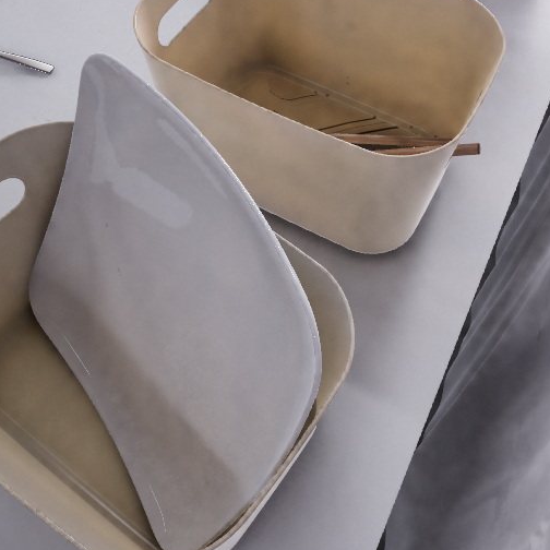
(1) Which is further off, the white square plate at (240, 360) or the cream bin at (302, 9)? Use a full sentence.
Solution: From the camera's viewpoint, the farther of the white square plate at (240, 360) and the cream bin at (302, 9) is the cream bin.
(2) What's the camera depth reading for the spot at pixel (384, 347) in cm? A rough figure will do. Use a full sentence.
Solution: Along the camera's viewing axis, the spot at pixel (384, 347) is 48 cm out.
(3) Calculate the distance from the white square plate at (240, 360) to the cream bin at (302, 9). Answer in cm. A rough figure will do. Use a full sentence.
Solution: The Euclidean distance from the white square plate at (240, 360) to the cream bin at (302, 9) measures 35 cm.
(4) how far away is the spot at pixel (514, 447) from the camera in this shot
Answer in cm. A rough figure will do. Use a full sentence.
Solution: The distance between the lens and the spot at pixel (514, 447) is 50 cm.
